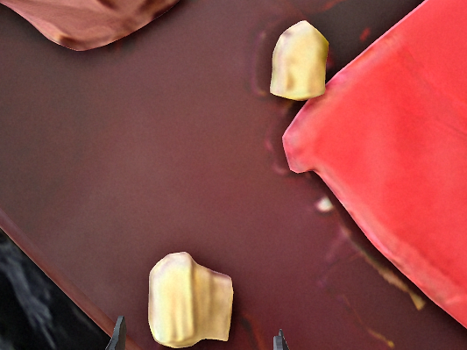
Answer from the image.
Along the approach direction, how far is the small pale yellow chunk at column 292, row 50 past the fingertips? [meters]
0.048

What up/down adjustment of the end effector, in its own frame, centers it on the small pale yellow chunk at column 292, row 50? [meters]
0.056 up

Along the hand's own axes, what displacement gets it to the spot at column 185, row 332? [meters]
0.004 left, 0.014 down and 0.013 forward

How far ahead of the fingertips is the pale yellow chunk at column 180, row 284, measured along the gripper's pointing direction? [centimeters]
1.9

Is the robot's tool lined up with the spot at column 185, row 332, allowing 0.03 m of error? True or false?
True

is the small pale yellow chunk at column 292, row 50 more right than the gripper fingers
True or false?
True

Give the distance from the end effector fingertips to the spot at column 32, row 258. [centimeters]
5.7

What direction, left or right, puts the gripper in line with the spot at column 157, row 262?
left

